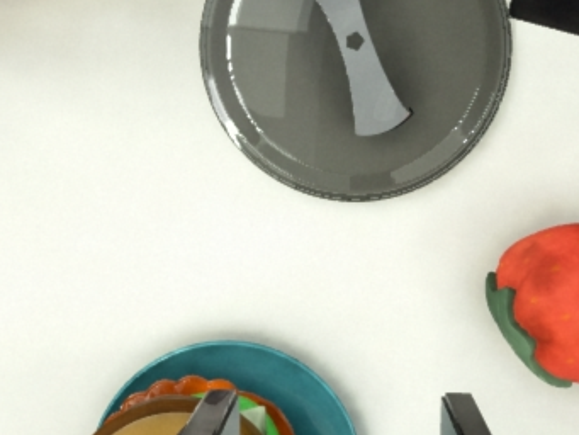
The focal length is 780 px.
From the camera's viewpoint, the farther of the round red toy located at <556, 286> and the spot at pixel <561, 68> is the spot at pixel <561, 68>.
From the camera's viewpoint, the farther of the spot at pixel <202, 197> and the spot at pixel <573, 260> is the spot at pixel <202, 197>.
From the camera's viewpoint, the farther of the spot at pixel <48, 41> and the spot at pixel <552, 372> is the spot at pixel <48, 41>.
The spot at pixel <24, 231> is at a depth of 29.5 cm.
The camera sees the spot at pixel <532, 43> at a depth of 27.5 cm.
